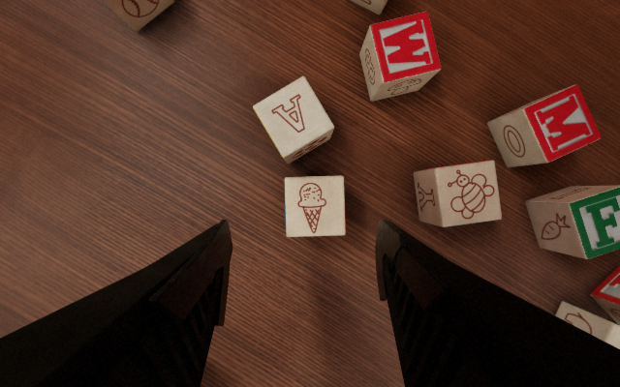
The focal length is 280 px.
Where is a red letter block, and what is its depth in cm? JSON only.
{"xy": [401, 69], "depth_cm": 14.1}
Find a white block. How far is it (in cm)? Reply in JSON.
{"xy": [314, 217], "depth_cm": 14.0}
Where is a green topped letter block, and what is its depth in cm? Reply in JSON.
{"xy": [598, 215], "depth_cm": 14.0}
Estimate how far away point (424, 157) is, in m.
0.171
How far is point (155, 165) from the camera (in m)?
0.170
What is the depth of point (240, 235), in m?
0.171
